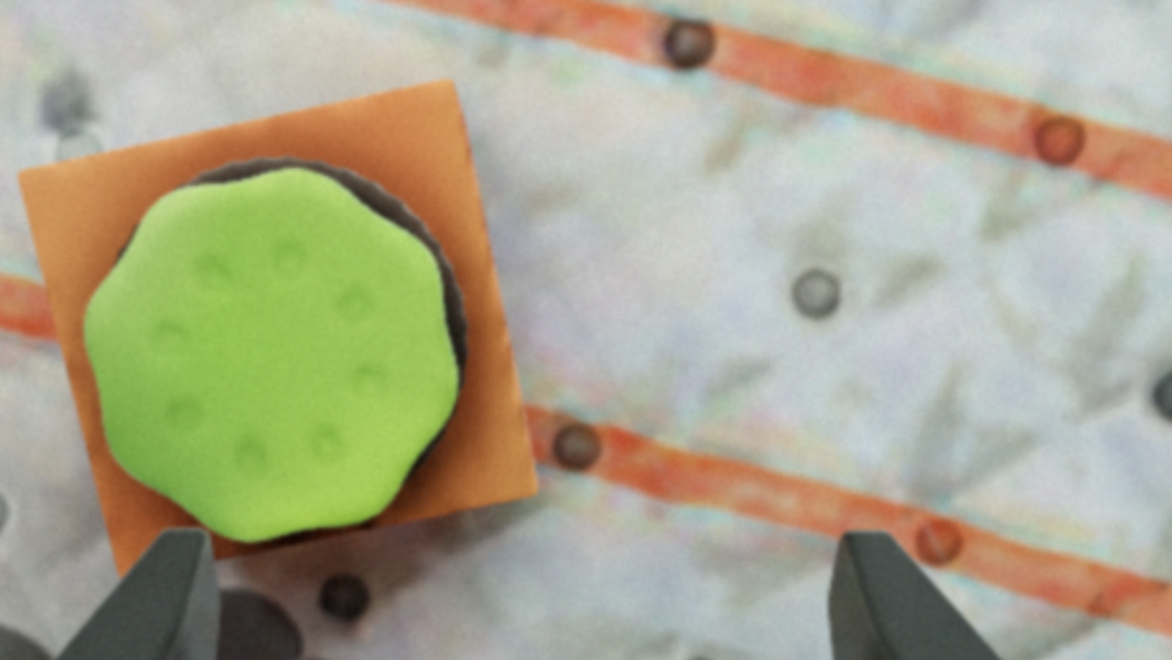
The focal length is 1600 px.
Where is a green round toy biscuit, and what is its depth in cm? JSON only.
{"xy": [258, 286], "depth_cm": 19.4}
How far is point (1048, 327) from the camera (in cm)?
27.1
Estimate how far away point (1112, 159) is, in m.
0.266
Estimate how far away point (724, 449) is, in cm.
27.4
